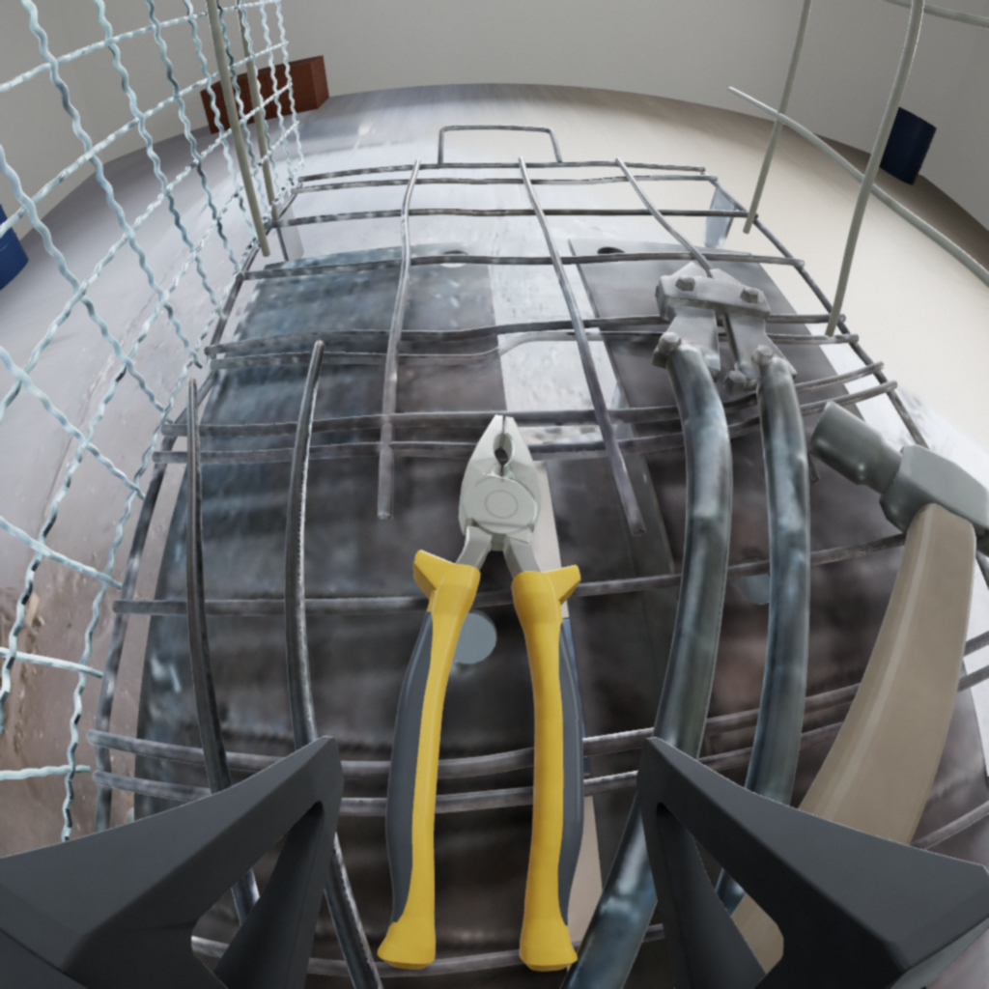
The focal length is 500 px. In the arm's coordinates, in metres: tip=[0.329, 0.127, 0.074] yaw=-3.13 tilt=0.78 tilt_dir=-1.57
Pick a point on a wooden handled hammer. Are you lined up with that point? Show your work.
Wooden handled hammer: at (927, 634)
Spot straight below the gripper: (490, 768)
Error right in the picture ≈ 0.147 m
Error up in the picture ≈ 0.021 m
Picture right, in the arm's axes = (cos(yaw), sin(yaw)) = (cos(-3.13), sin(-3.13)) = (-1.000, -0.012)
Picture up, in the arm's axes = (-sin(yaw), cos(yaw)) = (0.012, -1.000)
Move = error right × picture right + error up × picture up = 0.147 × (-1.000, -0.012) + 0.021 × (0.012, -1.000) = (-0.147, -0.023) m
Target = tip + move = (0.329, 0.127) + (-0.147, -0.023) = (0.182, 0.104) m
Length of the move = √((-0.147)² + (-0.023)²) = 0.149 m
Lined up (within 0.02 m)? 0.149 ≥ 0.02, so no
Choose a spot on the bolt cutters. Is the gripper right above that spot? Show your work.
Bolt cutters: at (782, 427)
Spot straight below the gripper: (490, 768)
Error right in the picture ≈ 0.119 m
Error up in the picture ≈ 0.117 m
Picture right, in the arm's axes = (cos(yaw), sin(yaw)) = (cos(-3.13), sin(-3.13)) = (-1.000, -0.012)
Picture up, in the arm's axes = (-sin(yaw), cos(yaw)) = (0.012, -1.000)
Move = error right × picture right + error up × picture up = 0.119 × (-1.000, -0.012) + 0.117 × (0.012, -1.000) = (-0.118, -0.118) m
Target = tip + move = (0.329, 0.127) + (-0.118, -0.118) = (0.211, 0.009) m
Length of the move = √((-0.118)² + (-0.118)²) = 0.167 m
Lined up (within 0.02 m)? 0.167 ≥ 0.02, so no
